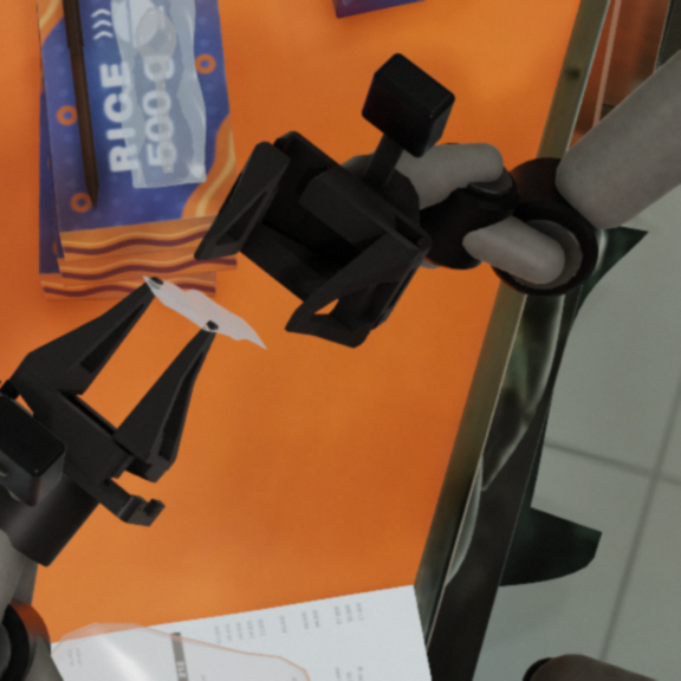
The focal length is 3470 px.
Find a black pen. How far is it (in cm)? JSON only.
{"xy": [76, 72], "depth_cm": 202.8}
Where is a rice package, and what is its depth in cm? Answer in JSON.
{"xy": [97, 235], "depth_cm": 201.8}
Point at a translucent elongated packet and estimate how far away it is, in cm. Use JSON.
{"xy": [176, 300], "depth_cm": 170.8}
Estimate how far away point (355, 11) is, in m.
2.21
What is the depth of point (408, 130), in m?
1.84
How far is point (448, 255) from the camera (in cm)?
195.4
